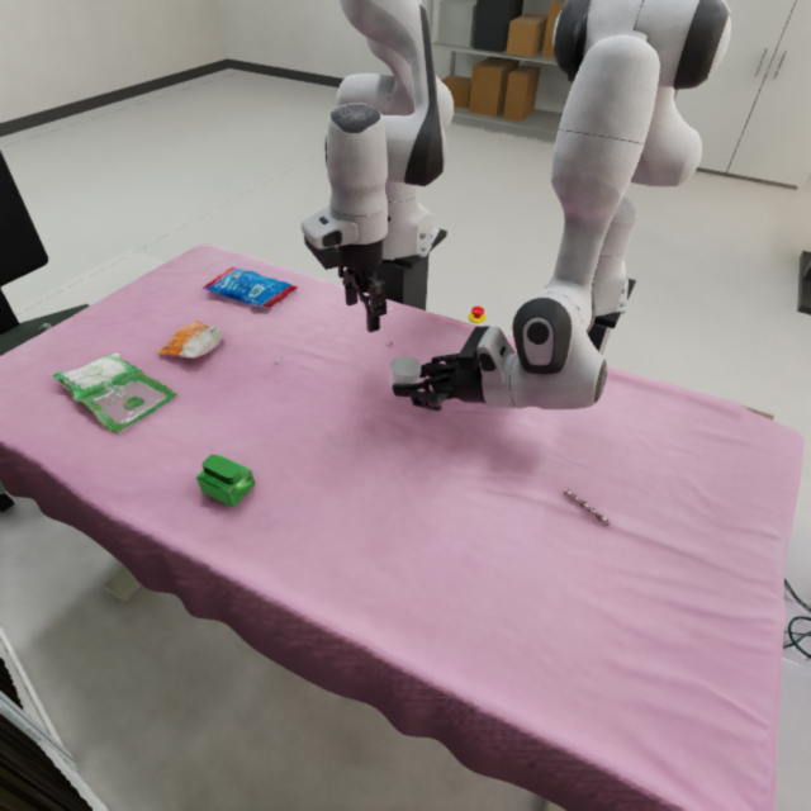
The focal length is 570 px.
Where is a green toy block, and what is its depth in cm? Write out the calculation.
Pixel: (227, 472)
Endpoints: (203, 468), (248, 491)
Size in the image = √((248 − 203)² + (491 − 468)²) = 51 px
Physical size ≈ 7.5 cm
Depth = focal length × physical size / size in the image = 570 × 7.5 / 51 = 83.8 cm
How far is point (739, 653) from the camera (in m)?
0.712
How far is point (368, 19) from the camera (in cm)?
84.9
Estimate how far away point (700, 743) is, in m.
0.636
